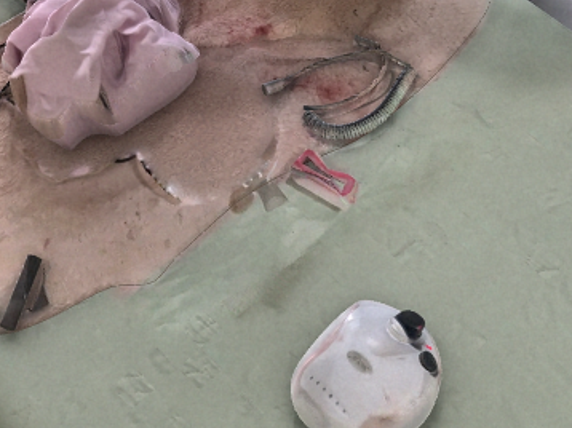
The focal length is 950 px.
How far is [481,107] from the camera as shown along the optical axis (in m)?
1.068

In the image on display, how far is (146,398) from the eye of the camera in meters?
0.957

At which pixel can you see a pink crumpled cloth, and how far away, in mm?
[88,47], 1049 mm

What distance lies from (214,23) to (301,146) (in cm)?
20.3

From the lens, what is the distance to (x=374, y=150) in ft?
3.474

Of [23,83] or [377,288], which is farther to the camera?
[23,83]

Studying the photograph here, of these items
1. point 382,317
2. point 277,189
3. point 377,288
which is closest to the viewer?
point 382,317

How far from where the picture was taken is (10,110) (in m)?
1.136

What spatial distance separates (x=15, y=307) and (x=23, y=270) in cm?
4.1

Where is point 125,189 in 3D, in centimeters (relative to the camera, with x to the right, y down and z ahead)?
(-17.5, -2.6, 107.3)

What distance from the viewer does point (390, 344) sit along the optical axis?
34.80 inches

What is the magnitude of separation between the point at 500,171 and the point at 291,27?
30.7cm

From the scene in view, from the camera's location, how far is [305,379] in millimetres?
888

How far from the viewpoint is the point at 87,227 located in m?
1.053

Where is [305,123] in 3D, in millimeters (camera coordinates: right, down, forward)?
(23, -100, 1073)

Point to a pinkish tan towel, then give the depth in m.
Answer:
(190, 162), 1.078 m

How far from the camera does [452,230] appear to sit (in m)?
1.001

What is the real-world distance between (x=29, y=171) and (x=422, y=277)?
45.2cm

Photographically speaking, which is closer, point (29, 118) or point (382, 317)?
point (382, 317)
